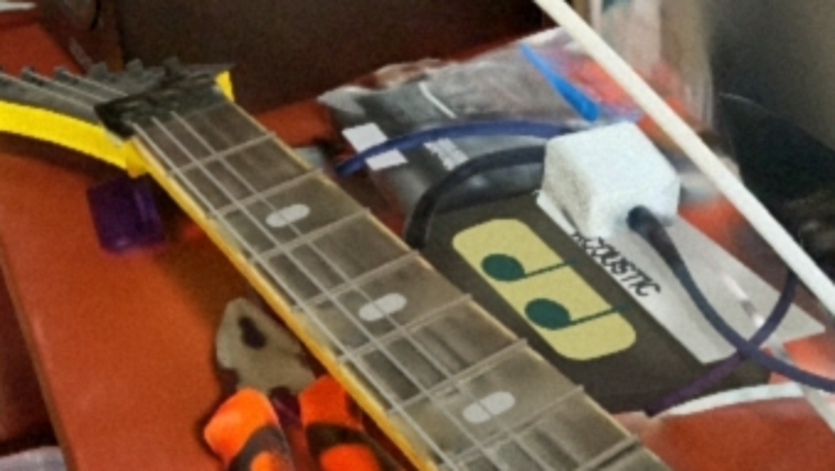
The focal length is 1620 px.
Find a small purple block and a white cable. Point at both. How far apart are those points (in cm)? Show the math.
Small purple block: at (131, 208), depth ~ 66.7 cm
White cable: at (668, 122), depth ~ 32.6 cm
Gap across the image ~ 14.6 cm
Depth gap = 66.7 - 32.6 = 34.1 cm
Straight-line distance = sqrt(gap across the image**2 + depth gap**2) = sqrt(14.6**2 + 34.1**2) = 37.1 cm
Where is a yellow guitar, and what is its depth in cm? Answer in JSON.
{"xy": [530, 447], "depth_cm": 40.4}
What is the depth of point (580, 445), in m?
0.402
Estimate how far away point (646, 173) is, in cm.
57.7
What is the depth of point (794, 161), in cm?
59.2
